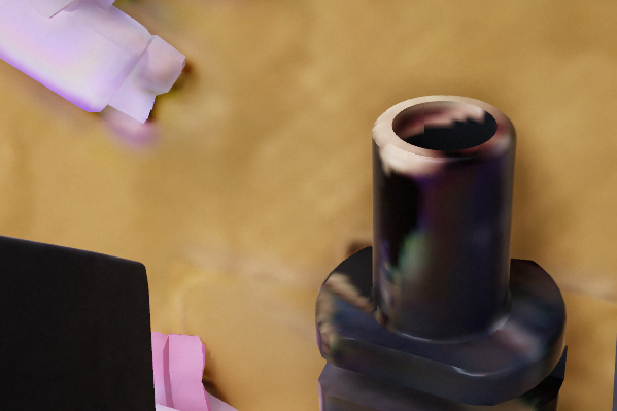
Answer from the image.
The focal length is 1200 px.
1. Can you confirm the jaws are lined up with point [308, 364] to within 1.5 cm? Answer yes or no.
no
2. Point [193, 332] sideways from the fingers: how far? Measure in cm. A rough figure will do.
left: 2 cm
3. Distance from the jaw tips to point [308, 364] along the approach axis? Measure in cm. A rough figure will do.
approx. 5 cm
4. Could you estimate how far point [193, 332] is from the camera? Measure in cm. A rough figure will do.
approx. 15 cm
